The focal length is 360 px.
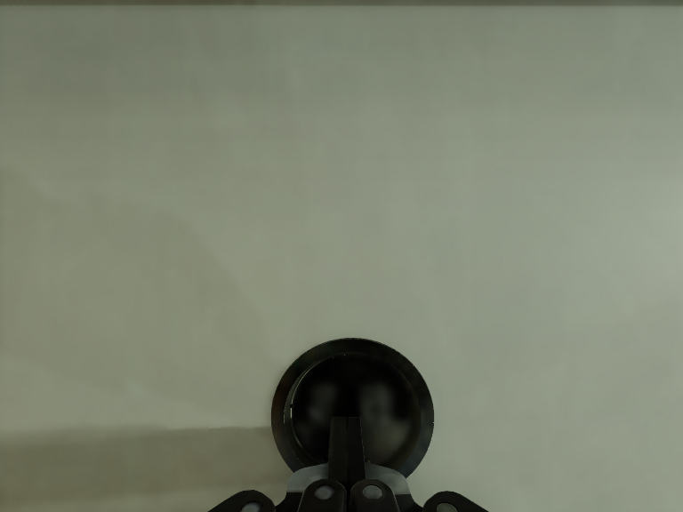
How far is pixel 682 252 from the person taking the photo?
133 mm

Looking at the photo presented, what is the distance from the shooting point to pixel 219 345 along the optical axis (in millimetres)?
137

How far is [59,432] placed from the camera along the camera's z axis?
5.50 inches

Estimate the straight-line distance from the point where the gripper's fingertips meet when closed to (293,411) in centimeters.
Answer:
2.4

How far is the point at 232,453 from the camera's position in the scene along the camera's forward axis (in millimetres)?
139

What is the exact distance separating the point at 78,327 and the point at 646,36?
236 millimetres

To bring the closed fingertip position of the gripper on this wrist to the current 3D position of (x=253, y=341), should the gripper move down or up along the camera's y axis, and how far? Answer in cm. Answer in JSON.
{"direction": "up", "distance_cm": 4.1}

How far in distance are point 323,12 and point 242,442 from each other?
0.538ft

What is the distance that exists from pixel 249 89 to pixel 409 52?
60mm

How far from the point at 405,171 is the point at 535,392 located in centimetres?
9.7

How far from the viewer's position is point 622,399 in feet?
0.444

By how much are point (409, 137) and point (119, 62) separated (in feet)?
0.365

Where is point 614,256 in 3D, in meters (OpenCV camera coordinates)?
(0.101, 0.000, 0.133)

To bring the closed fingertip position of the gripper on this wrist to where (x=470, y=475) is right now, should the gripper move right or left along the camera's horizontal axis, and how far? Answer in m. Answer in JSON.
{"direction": "right", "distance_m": 0.048}

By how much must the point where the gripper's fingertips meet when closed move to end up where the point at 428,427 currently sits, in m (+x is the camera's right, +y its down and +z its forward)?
(0.031, -0.009, -0.005)

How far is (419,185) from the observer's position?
0.134 metres

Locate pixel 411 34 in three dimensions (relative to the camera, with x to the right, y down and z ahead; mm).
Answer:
(25, -81, 132)

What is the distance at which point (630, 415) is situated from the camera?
0.136 metres

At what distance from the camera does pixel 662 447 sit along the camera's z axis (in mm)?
136

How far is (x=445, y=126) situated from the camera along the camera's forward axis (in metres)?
0.133

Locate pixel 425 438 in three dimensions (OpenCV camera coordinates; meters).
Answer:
(0.032, 0.069, 0.136)

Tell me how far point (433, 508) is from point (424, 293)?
6.7 centimetres
